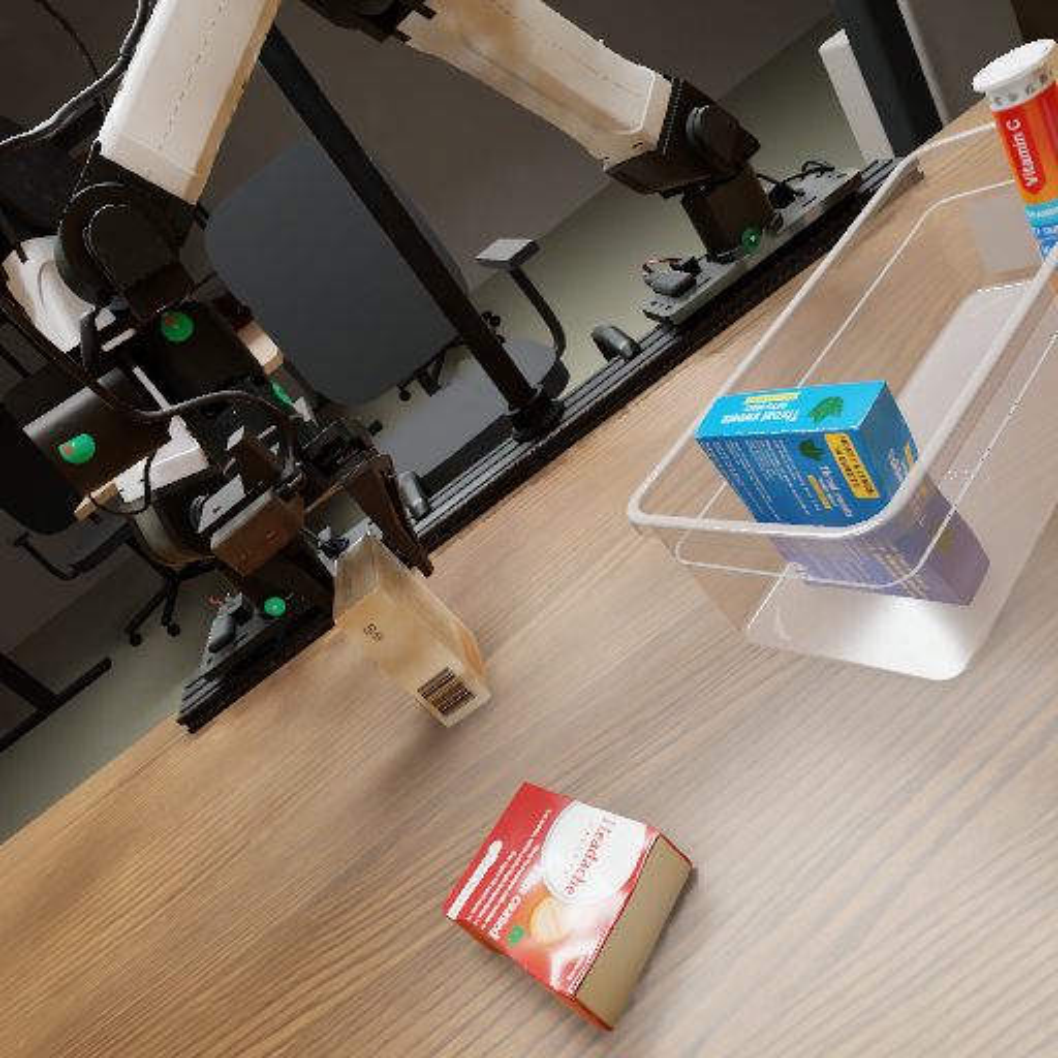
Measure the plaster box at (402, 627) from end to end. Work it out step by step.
Physical size ≈ 12.9 cm
Edge pixels: (335, 560), (481, 705)
Size in the image = √((481 − 335)² + (705 − 560)²) = 206 px
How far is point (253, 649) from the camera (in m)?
0.703
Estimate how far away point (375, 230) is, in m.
1.939
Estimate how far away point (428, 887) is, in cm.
41.8
